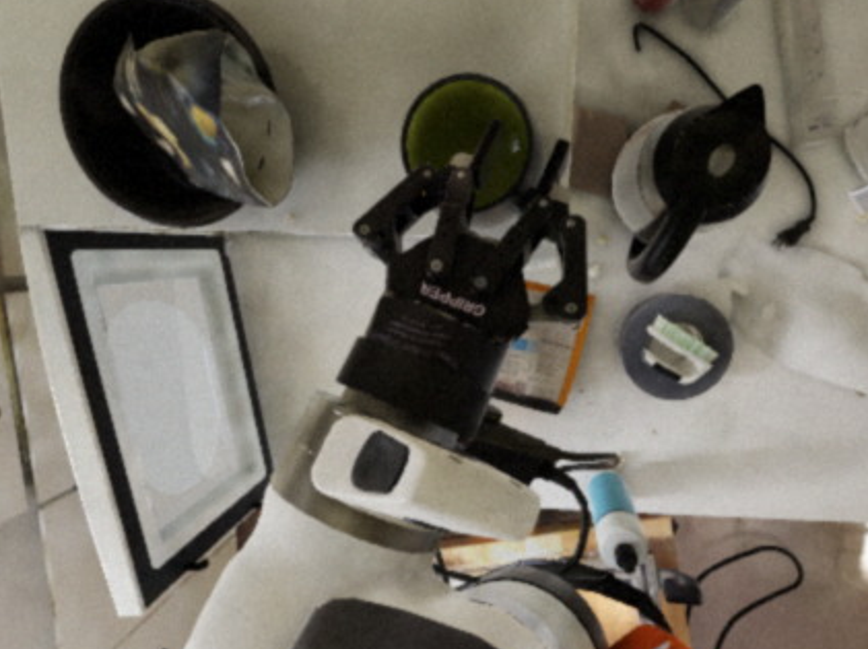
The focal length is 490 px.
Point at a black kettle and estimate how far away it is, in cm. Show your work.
Location: (687, 169)
Edges: (625, 222), (764, 113)
Apparent size = √((764 - 625)² + (222 - 113)²) = 177 px
Real size ≈ 19.0 cm
Depth = focal length × real size / apparent size = 490 × 19.0 / 177 = 52.6 cm
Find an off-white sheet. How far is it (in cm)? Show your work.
Location: (825, 316)
Edges: (808, 374), (841, 261)
Apparent size = √((841 - 808)² + (374 - 261)²) = 118 px
Real size ≈ 17.0 cm
Depth = focal length × real size / apparent size = 490 × 17.0 / 118 = 70.6 cm
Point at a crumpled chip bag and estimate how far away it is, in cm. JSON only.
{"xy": [213, 85], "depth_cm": 32.5}
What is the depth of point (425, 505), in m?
0.168
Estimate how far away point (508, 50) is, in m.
0.408
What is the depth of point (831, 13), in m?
0.651
